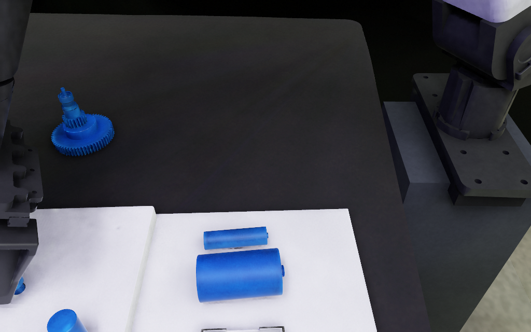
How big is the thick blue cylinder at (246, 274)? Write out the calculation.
Physical size ≈ 6.0 cm
Edge pixels: (196, 279), (284, 271)
Size in pixels = √((284 − 196)² + (279 − 271)²) = 88 px
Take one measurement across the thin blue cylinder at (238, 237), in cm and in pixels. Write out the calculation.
Physical size ≈ 5.1 cm
Edge pixels: (203, 240), (268, 235)
Size in pixels = √((268 − 203)² + (240 − 235)²) = 65 px
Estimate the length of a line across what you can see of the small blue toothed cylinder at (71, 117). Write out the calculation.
Physical size ≈ 2.2 cm
Edge pixels: (63, 121), (84, 113)
Size in pixels = √((84 − 63)² + (121 − 113)²) = 22 px
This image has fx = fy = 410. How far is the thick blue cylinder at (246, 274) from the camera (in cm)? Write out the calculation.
Depth = focal length × physical size / size in pixels = 410 × 6.0 / 88 = 28.0 cm
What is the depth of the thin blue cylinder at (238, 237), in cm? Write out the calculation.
Depth = focal length × physical size / size in pixels = 410 × 5.1 / 65 = 32.2 cm
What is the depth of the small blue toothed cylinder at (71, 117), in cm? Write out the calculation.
Depth = focal length × physical size / size in pixels = 410 × 2.2 / 22 = 41.0 cm
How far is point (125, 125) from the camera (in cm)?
46.0
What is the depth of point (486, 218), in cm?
42.2
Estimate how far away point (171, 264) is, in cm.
31.5
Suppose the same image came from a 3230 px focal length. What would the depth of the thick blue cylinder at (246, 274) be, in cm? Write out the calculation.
Depth = focal length × physical size / size in pixels = 3230 × 6.0 / 88 = 220.2 cm
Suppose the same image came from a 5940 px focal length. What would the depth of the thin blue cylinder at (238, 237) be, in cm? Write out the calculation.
Depth = focal length × physical size / size in pixels = 5940 × 5.1 / 65 = 466.1 cm
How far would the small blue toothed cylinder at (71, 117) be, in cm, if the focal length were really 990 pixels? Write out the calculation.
Depth = focal length × physical size / size in pixels = 990 × 2.2 / 22 = 99.0 cm
